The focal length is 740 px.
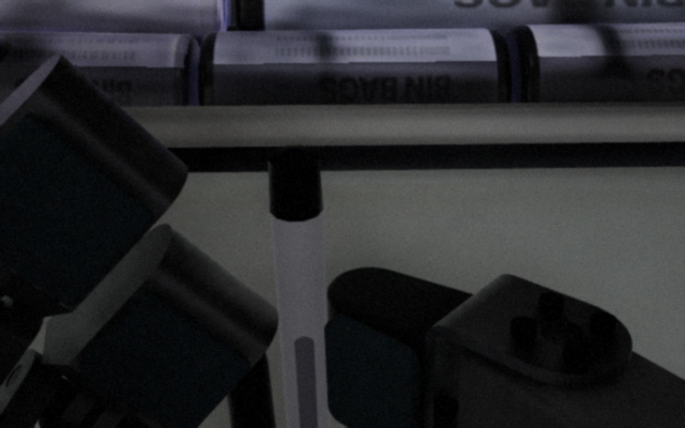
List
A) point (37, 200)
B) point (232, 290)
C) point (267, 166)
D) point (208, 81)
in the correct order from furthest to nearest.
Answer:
point (208, 81), point (267, 166), point (232, 290), point (37, 200)

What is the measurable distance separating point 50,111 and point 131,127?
0.01 metres

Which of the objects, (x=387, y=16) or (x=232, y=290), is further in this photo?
(x=387, y=16)

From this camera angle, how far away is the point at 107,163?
0.10 metres

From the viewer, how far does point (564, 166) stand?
14.6 centimetres

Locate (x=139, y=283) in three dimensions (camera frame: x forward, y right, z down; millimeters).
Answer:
(112, -31, 10)

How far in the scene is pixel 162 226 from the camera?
0.12 m

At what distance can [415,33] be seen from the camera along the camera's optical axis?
12.27 inches

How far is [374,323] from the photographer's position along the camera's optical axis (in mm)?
120

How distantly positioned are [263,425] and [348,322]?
0.04 meters

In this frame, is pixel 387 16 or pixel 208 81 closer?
pixel 208 81

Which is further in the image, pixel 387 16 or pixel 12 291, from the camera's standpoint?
pixel 387 16

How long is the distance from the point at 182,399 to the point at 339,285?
3.3cm

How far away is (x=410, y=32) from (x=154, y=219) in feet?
0.74

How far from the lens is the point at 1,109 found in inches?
4.15

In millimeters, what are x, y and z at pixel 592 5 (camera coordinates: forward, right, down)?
(331, 112, -93)

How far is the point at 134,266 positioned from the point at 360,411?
4.4 centimetres

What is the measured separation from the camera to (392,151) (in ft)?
0.47

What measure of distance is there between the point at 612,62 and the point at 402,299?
0.22 metres

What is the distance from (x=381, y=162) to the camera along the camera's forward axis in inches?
5.70

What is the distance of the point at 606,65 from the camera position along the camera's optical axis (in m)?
0.30

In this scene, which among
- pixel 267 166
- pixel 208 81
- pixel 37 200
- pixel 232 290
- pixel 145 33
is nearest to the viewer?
pixel 37 200

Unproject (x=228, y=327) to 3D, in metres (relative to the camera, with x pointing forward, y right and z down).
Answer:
(0.119, -0.018, 0.018)
